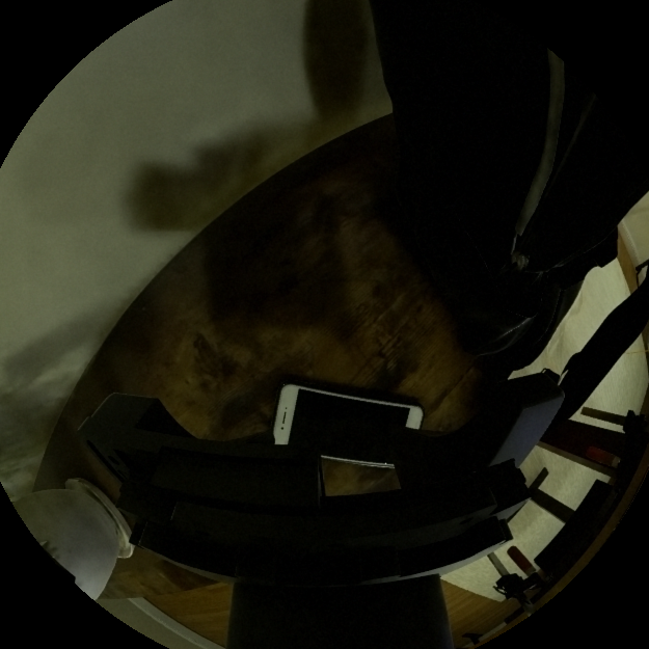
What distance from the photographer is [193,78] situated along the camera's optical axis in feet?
0.31

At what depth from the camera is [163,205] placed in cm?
18.5

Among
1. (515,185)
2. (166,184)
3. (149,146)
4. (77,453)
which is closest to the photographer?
(515,185)

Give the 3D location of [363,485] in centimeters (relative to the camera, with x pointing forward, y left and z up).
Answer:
(21.3, -4.1, -16.5)

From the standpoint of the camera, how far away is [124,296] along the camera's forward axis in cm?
23.2

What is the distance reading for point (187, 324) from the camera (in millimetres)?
223

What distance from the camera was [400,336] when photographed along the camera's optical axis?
22.6cm

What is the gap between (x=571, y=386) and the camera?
5.74 inches

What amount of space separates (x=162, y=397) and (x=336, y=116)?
394 millimetres

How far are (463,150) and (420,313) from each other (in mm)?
169

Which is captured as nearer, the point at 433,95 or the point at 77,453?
the point at 433,95

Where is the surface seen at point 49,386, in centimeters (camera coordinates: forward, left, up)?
(18.2, 39.0, -8.8)

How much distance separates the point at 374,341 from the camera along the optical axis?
0.739 ft

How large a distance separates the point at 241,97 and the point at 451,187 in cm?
18.8

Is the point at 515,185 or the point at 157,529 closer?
the point at 157,529

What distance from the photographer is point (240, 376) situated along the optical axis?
22.0 cm

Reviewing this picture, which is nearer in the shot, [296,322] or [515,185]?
[515,185]

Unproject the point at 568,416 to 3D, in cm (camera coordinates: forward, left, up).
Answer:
(13.4, -22.3, -8.4)

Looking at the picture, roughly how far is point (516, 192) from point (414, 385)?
0.632 ft

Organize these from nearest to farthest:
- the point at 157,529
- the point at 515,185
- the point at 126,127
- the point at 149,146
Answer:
1. the point at 157,529
2. the point at 515,185
3. the point at 126,127
4. the point at 149,146

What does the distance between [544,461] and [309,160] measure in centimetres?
186.9

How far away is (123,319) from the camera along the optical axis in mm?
221

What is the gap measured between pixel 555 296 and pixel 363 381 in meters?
0.20
